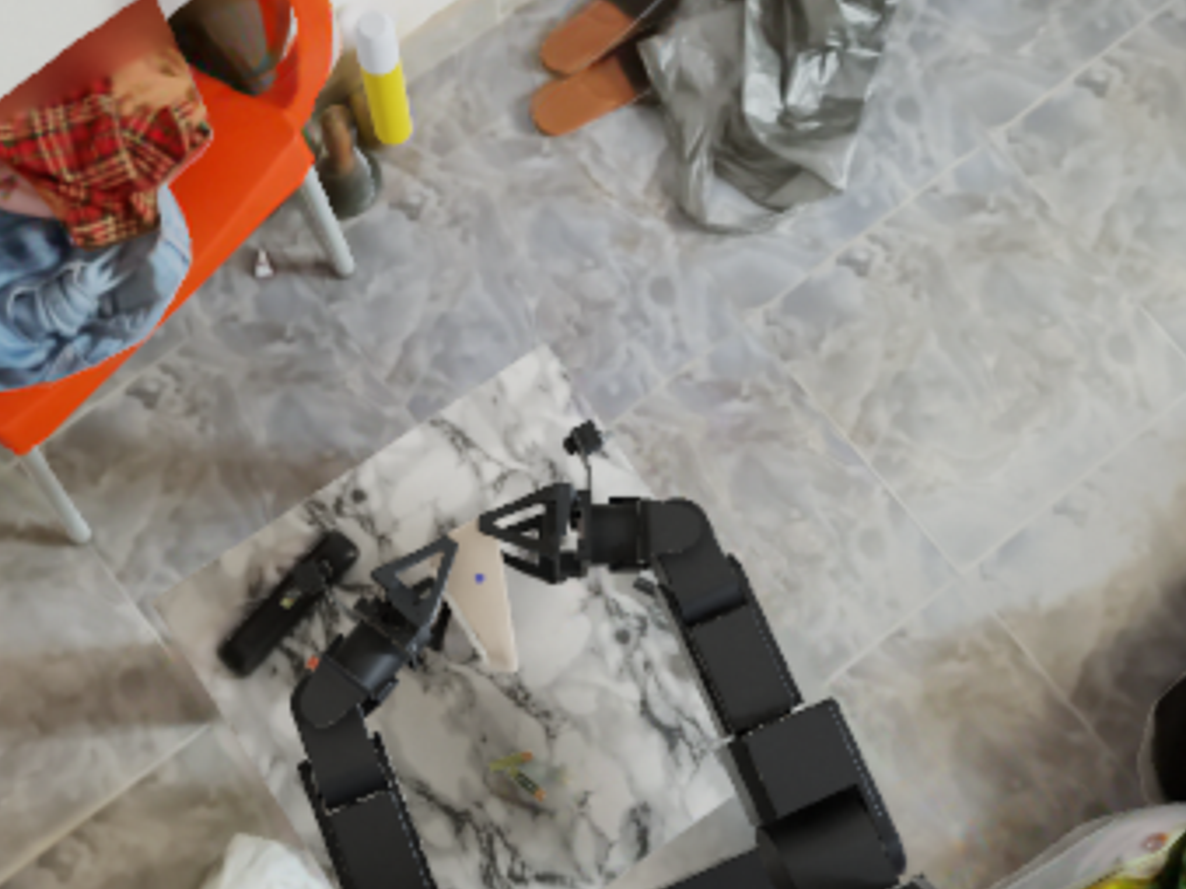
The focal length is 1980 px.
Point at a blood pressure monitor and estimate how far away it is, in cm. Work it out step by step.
Position in the image: (477, 603)
Opposite edges: (466, 521), (488, 668)
Apparent size = √((488 − 466)² + (668 − 521)²) = 149 px
Physical size ≈ 13.2 cm
Depth = focal length × physical size / apparent size = 1980 × 13.2 / 149 = 175.4 cm
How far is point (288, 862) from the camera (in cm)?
221.6
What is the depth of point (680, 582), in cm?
178.0
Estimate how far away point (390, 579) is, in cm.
173.1
